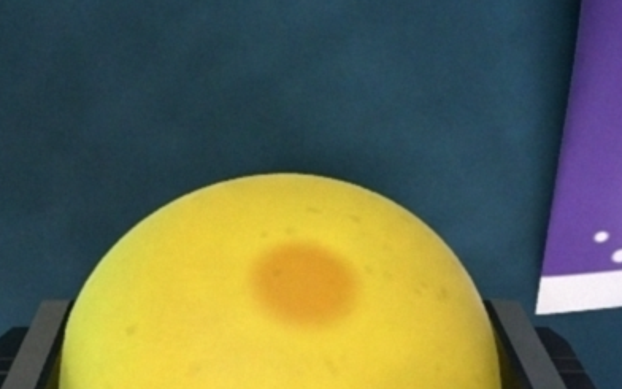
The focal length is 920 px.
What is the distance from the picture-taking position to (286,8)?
0.190 meters

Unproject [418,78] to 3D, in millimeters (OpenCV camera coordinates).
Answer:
(23, -25, 197)

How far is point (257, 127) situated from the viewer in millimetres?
199

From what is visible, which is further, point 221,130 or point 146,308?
point 221,130

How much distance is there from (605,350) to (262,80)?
0.105m

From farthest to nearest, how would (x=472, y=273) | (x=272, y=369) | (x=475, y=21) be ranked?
(x=472, y=273) > (x=475, y=21) > (x=272, y=369)

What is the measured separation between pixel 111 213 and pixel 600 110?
10.6 centimetres

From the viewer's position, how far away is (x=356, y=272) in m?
0.140

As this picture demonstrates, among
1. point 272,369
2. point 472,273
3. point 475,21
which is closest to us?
point 272,369

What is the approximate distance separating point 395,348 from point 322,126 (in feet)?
0.250

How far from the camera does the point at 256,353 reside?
0.129 metres

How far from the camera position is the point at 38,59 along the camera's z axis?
7.52 inches

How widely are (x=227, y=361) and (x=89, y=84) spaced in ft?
0.288

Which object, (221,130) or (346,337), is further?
(221,130)

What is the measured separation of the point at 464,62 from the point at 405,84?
0.52 inches

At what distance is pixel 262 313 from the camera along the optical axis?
0.433ft

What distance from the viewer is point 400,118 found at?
0.656 ft

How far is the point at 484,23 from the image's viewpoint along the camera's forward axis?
0.635ft

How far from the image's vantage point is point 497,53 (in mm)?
196

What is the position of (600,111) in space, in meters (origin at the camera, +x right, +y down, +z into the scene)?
(0.058, -0.017, 0.187)

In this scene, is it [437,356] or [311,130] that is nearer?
[437,356]

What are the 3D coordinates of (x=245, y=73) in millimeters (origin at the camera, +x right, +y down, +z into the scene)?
(-14, -26, 195)

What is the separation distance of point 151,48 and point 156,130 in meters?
0.018
